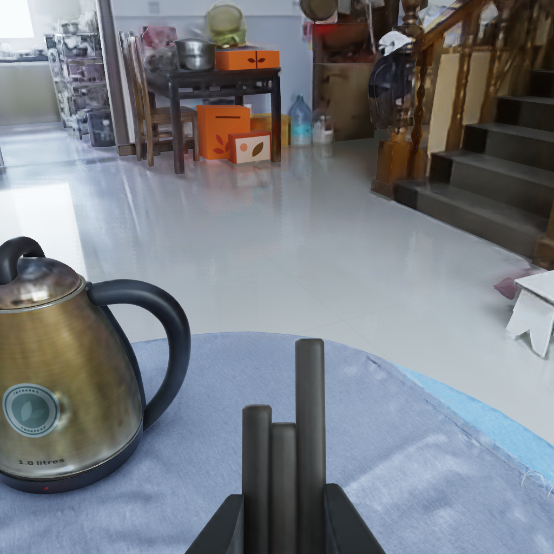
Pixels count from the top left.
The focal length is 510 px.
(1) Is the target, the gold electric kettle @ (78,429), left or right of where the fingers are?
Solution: My answer: left.
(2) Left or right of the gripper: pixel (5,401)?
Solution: Pixel (5,401)? left.
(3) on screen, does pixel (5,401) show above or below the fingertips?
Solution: Pixel (5,401) appears above the fingertips in the picture.
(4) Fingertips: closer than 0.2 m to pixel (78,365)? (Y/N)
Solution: N
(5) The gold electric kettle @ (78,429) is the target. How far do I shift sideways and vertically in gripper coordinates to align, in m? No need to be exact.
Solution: The gripper should go 0.20 m to the left and 0.21 m down.
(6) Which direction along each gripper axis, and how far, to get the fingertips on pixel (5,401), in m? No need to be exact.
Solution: In the end effector's own frame, reaching pixel (5,401) takes a move of 0.26 m to the left, 0.18 m down and 0.31 m forward.
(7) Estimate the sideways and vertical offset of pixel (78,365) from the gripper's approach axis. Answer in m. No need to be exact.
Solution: To line the gripper up with pixel (78,365) in its own frame, it should move 0.19 m to the left and 0.15 m down.
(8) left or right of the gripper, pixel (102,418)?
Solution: Left, I think.
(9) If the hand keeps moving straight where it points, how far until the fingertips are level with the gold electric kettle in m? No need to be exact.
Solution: I'd say 0.31 m.
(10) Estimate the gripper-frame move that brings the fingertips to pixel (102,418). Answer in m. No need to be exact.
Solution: Measured from the fingertips in the gripper's frame, pixel (102,418) lies 0.18 m to the left, 0.21 m down and 0.33 m forward.
